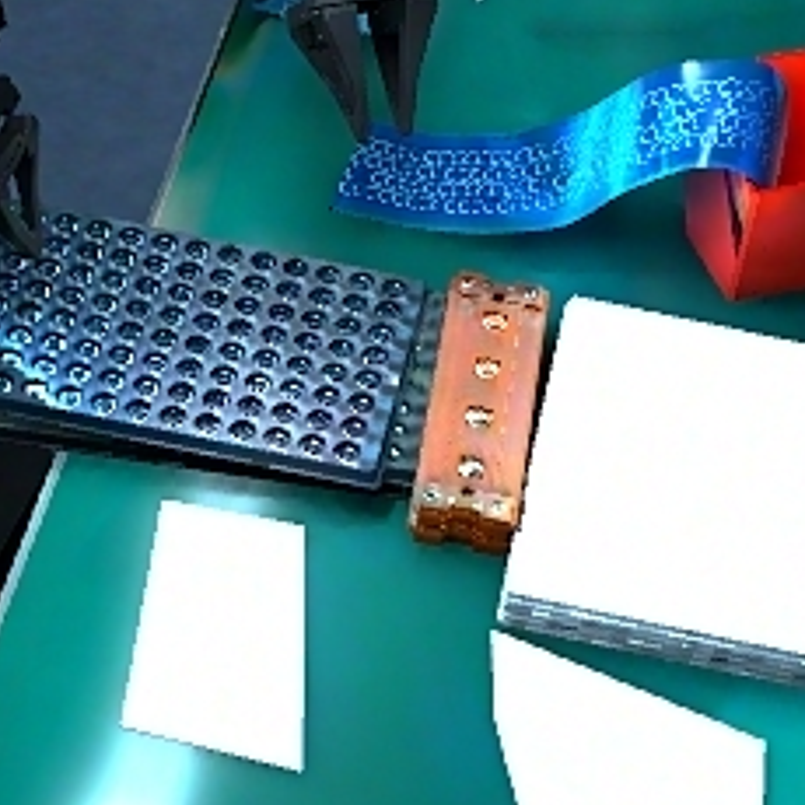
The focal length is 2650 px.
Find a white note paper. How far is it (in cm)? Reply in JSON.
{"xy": [211, 687], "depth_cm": 140.5}
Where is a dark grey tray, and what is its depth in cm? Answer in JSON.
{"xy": [421, 376], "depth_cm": 154.7}
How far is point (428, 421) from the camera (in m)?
1.514
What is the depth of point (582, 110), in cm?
176.1
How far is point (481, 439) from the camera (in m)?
1.509
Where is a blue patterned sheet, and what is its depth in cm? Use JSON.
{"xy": [579, 148], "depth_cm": 167.1}
